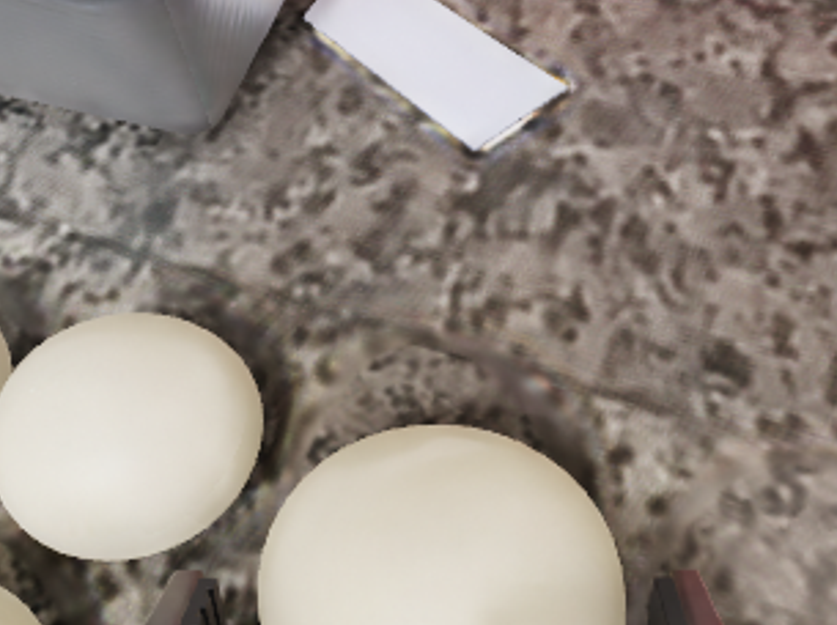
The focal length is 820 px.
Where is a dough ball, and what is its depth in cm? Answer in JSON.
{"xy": [454, 609], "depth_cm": 12.7}
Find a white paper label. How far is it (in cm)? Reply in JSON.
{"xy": [410, 23], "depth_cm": 22.9}
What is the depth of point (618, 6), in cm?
22.9
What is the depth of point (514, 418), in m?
0.183
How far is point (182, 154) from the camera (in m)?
0.219
